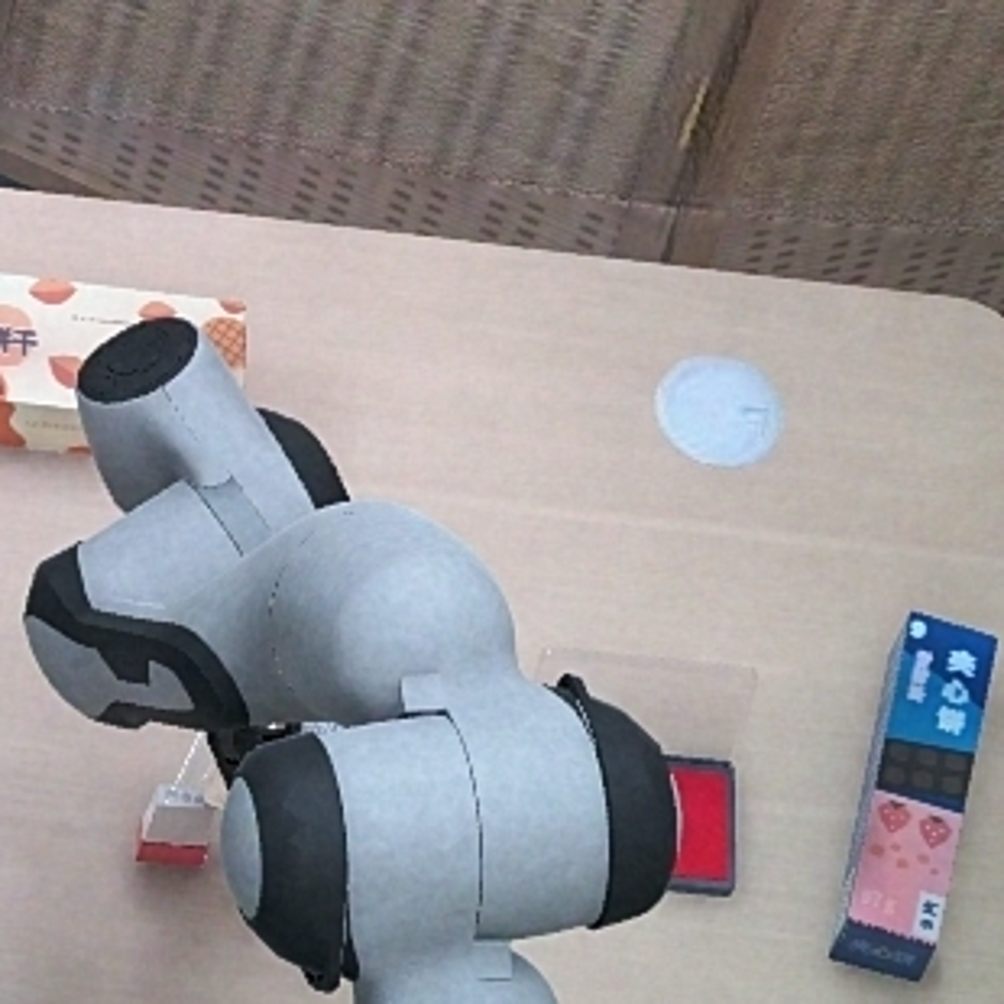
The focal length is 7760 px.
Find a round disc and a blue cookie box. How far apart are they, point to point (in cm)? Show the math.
Round disc: pixel (704, 429), depth ≈ 459.3 cm
Blue cookie box: pixel (905, 824), depth ≈ 441.6 cm
Difference across the image ≈ 24.1 cm
Depth difference = 459.3 - 441.6 = 17.7 cm
Total distance = √(difference across the image² + depth difference²) = √(24.1² + 17.7²) = 29.9 cm
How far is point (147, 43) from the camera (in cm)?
528.0
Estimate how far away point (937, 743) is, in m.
4.447
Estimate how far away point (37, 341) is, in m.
4.505
